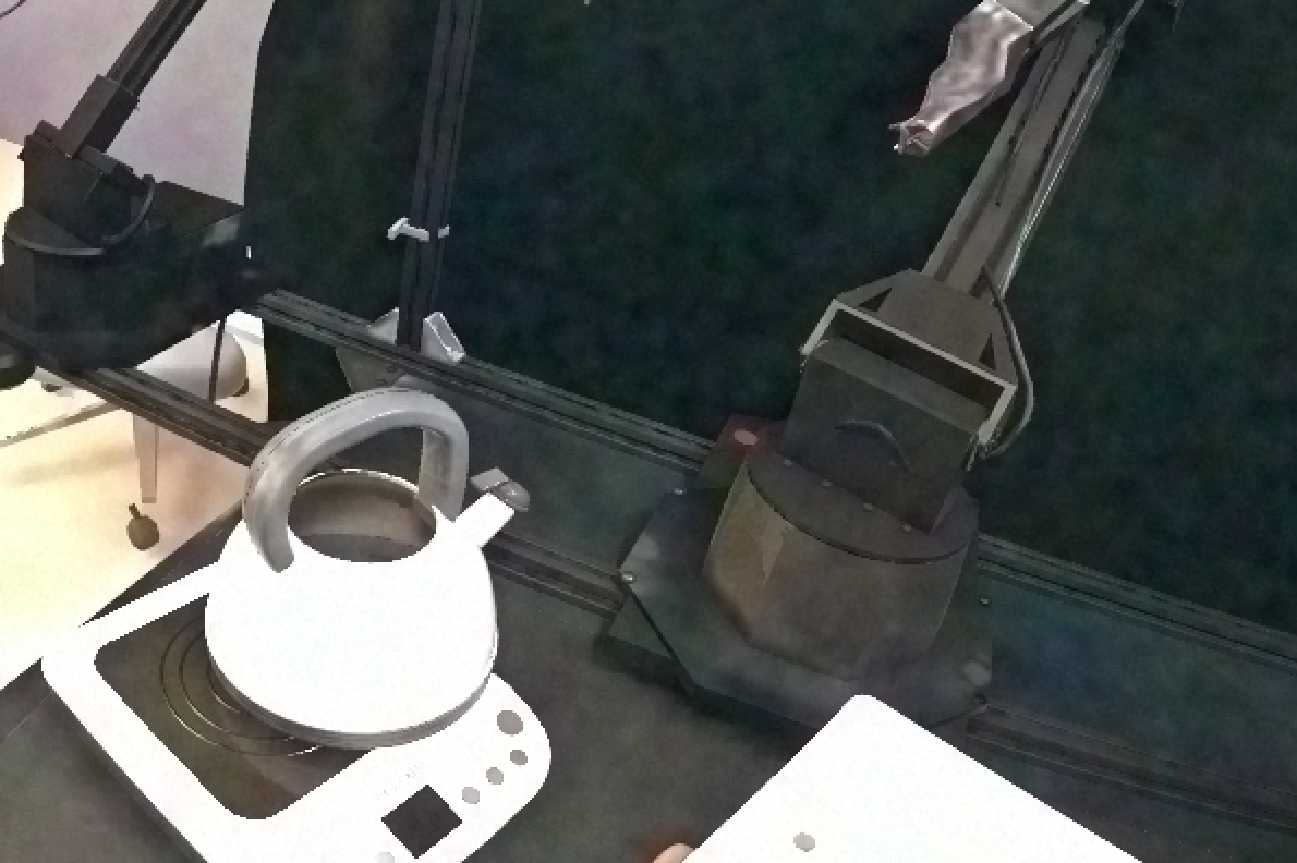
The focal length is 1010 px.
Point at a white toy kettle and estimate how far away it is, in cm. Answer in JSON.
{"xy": [312, 572], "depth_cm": 36.0}
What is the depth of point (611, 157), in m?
0.62
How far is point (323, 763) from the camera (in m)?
0.36
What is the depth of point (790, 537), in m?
0.45
